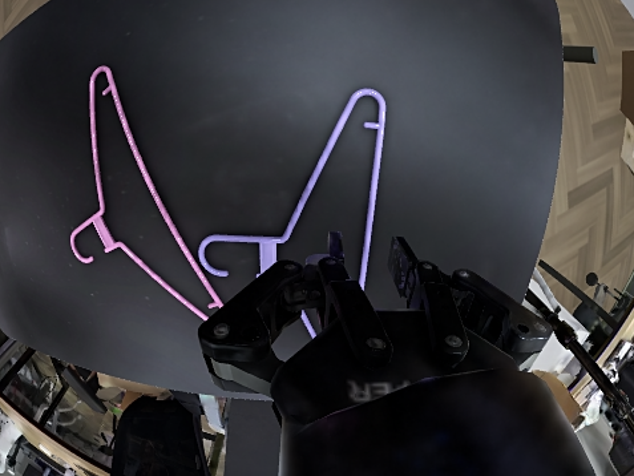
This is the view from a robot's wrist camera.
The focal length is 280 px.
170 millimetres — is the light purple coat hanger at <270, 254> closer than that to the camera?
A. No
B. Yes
A
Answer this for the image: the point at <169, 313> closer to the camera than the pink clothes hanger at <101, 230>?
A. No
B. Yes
A
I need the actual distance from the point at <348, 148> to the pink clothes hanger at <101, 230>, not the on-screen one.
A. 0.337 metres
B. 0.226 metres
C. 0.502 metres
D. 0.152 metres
A
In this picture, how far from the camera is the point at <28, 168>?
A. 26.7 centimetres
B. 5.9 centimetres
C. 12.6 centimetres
A
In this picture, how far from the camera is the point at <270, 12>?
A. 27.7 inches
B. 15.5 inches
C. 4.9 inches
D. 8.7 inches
D
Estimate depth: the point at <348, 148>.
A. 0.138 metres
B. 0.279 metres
B
